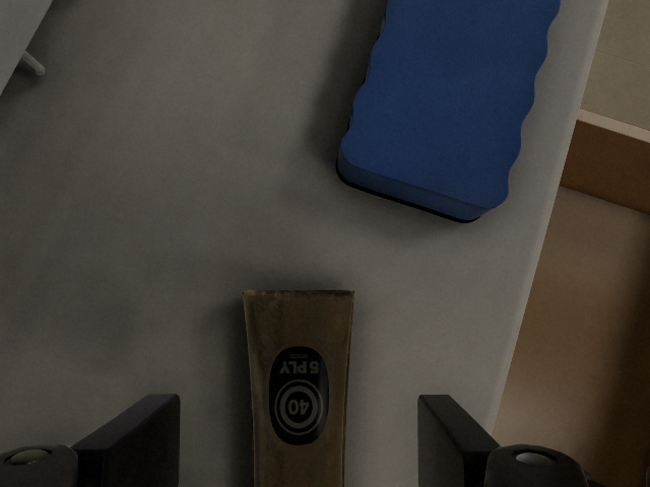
* **farther item, the red ping pong paddle @ [294, 447] vs pixel [298, 9]:** pixel [298, 9]
* **camera depth of pixel [320, 162]:** 0.162 m
* **lens-to-blue sponge @ [425, 102] distance:** 0.143 m
* **pixel [60, 84] depth:** 0.164 m
* **pixel [439, 288] camera distance:** 0.157 m
